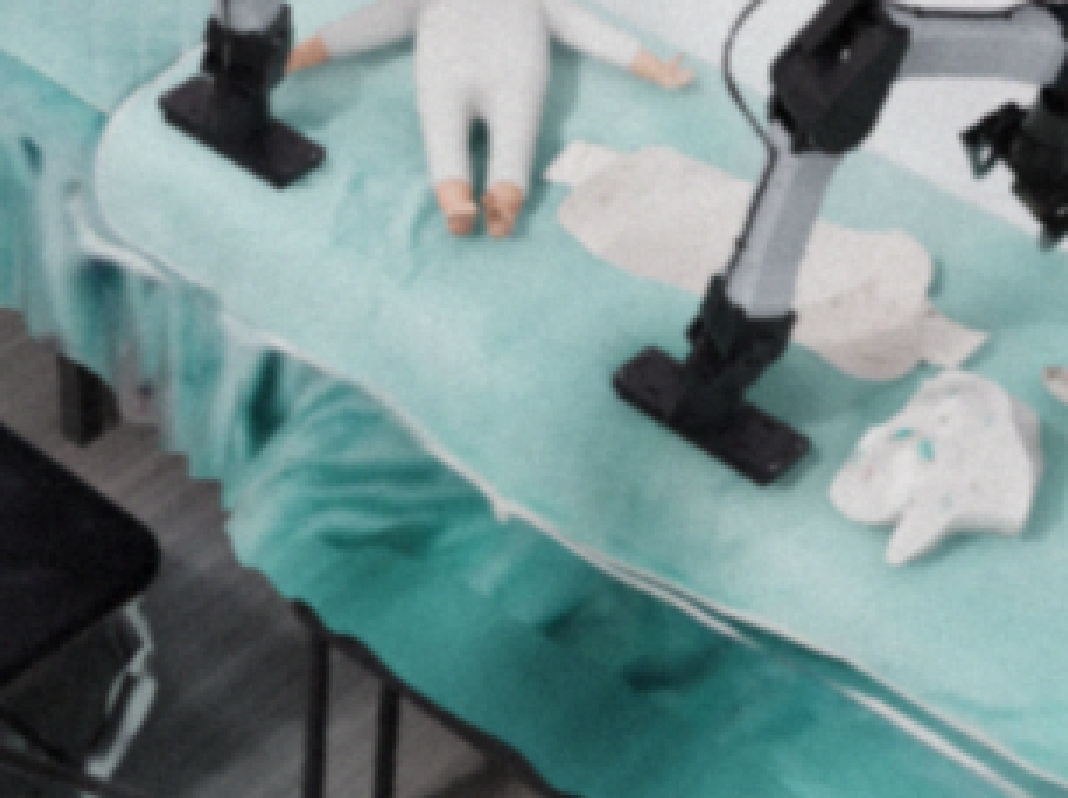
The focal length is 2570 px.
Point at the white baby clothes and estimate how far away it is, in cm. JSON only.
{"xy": [957, 470], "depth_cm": 240.1}
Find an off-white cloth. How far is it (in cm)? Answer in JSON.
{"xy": [695, 236], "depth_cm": 273.4}
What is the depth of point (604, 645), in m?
2.465
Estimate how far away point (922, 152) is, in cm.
291.2
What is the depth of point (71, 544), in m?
2.710
